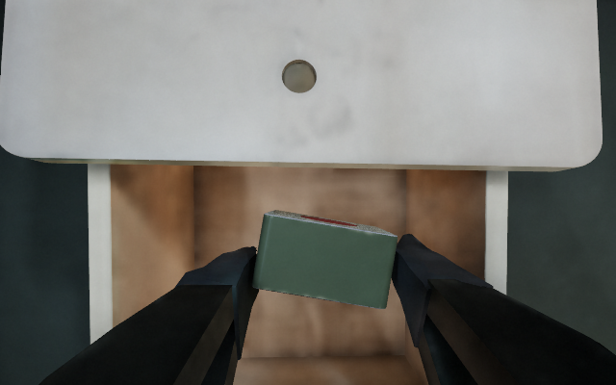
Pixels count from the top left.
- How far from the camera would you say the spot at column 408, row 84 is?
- Close to 10.3 cm.
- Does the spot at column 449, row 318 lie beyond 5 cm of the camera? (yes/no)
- yes
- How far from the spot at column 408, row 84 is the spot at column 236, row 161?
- Just about 4.7 cm.
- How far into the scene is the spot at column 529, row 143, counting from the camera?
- Roughly 10.2 cm.
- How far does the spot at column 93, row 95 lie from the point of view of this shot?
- Roughly 10.1 cm.
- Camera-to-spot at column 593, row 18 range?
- Maybe 10.5 cm.
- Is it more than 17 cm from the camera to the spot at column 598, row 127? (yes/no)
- no
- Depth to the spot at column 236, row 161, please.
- Its depth is about 10.0 cm.
